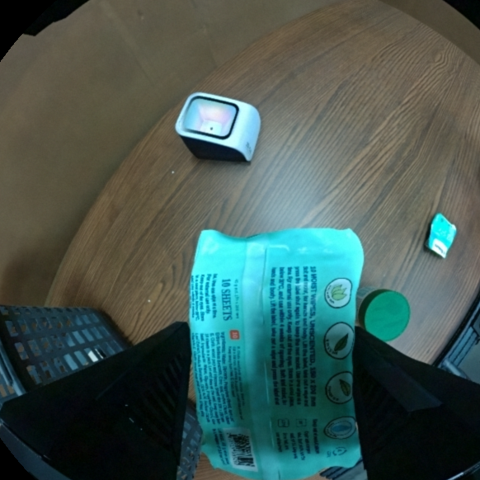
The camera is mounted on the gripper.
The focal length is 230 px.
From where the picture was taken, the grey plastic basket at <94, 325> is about 30.1 centimetres away.
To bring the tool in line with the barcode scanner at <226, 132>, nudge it left.
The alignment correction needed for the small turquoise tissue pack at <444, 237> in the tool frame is 29.9 centimetres to the right and 2.6 centimetres down.
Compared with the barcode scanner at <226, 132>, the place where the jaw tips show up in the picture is lower.
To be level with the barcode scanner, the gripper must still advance 29.1 centimetres.
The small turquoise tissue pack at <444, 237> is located 37.0 centimetres from the end effector's fingertips.
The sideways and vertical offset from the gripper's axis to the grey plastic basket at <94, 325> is 30.8 centimetres to the left and 16.9 centimetres down.
